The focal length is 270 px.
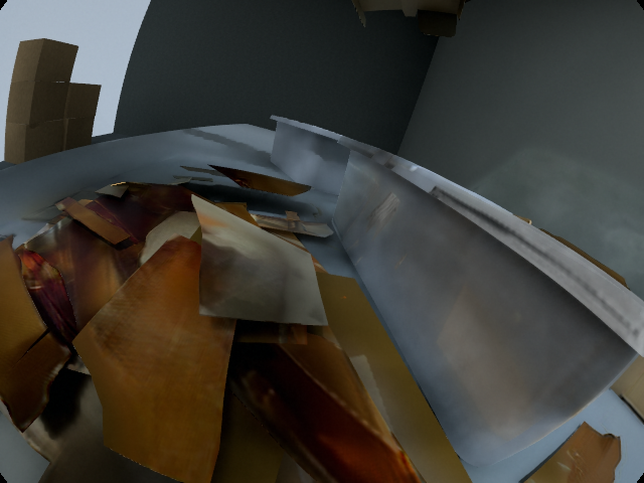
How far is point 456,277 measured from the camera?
4.12 inches

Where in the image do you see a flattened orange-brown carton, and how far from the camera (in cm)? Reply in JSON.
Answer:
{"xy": [161, 324], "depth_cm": 6.3}

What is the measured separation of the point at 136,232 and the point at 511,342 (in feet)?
0.57

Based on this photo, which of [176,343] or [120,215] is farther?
[120,215]

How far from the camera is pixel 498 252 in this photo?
0.276 ft

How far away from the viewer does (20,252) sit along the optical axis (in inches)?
3.00

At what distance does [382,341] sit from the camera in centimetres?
11.9

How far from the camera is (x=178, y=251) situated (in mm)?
94

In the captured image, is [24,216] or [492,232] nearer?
[492,232]

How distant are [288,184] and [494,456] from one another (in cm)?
24.6

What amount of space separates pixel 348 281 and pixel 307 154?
0.911ft

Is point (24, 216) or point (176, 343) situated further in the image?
point (24, 216)

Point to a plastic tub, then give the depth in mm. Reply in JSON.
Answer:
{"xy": [528, 303], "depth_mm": 68}

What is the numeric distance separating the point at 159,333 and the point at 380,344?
9.2cm

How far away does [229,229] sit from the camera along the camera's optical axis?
0.12 meters

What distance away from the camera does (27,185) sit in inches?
5.18

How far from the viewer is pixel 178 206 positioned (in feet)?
0.54

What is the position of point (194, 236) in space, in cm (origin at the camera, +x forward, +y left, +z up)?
(11.6, 5.8, 0.2)

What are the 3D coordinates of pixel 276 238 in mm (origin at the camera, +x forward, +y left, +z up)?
(143, 24, 1)
